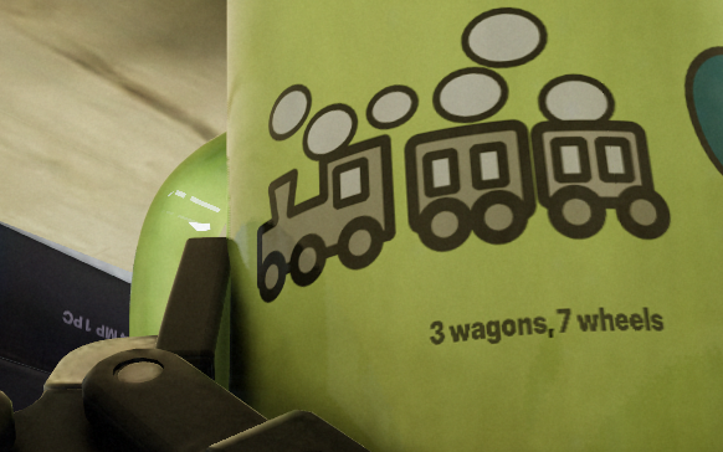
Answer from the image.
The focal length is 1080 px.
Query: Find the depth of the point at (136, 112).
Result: 8.9 inches, roughly.
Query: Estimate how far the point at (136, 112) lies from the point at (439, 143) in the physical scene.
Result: 4.7 inches or so.
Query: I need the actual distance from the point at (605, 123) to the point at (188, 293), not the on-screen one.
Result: I get 2.2 inches.
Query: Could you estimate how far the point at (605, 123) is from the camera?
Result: It's about 4.8 inches away.
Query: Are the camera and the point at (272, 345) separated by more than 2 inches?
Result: yes
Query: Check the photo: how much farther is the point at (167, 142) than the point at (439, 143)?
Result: About 4.6 inches.
